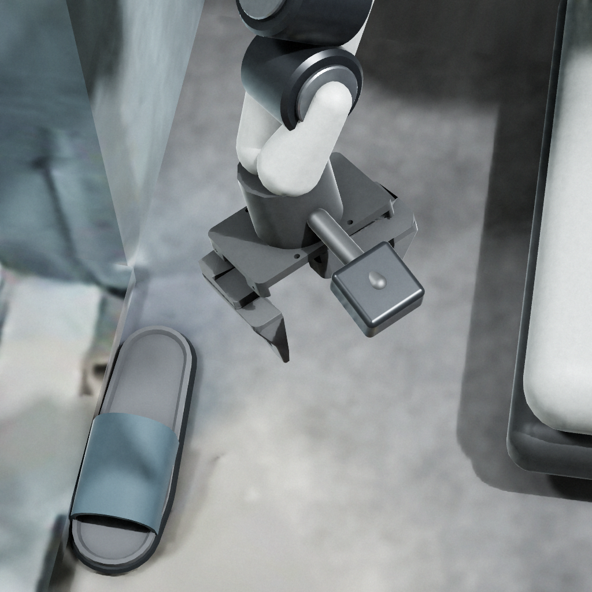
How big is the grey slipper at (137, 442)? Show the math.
True size ~ 23.8 cm
Edge pixels: (106, 572), (165, 326)
Size in the image = sqrt((165 - 106)**2 + (572 - 326)**2) = 253 px
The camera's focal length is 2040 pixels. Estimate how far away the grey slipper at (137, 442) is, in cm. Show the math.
Depth = focal length * true size / size in the image = 2040 * 23.8 / 253 = 191.9 cm
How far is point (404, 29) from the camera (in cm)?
202.1
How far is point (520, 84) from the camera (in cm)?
198.6
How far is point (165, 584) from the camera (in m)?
1.763
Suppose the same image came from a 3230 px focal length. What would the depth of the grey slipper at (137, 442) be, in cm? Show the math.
Depth = focal length * true size / size in the image = 3230 * 23.8 / 253 = 303.8 cm
